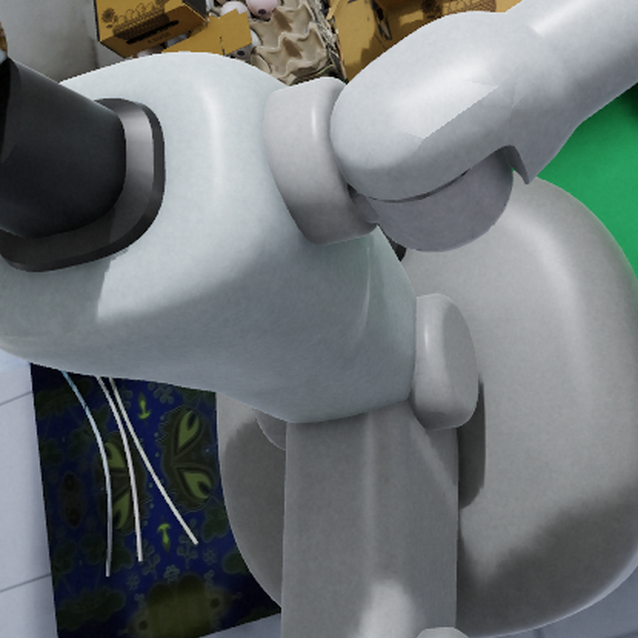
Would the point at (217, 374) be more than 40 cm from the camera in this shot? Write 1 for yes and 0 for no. 1
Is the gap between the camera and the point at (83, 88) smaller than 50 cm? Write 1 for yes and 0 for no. 0
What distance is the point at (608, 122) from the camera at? Roughly 135.8 cm.
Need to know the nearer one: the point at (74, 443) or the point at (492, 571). The point at (492, 571) is closer.
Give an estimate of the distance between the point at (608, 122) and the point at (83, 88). About 89.7 cm.
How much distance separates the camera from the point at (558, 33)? About 59.7 cm.
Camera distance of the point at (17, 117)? Approximately 54.7 cm.
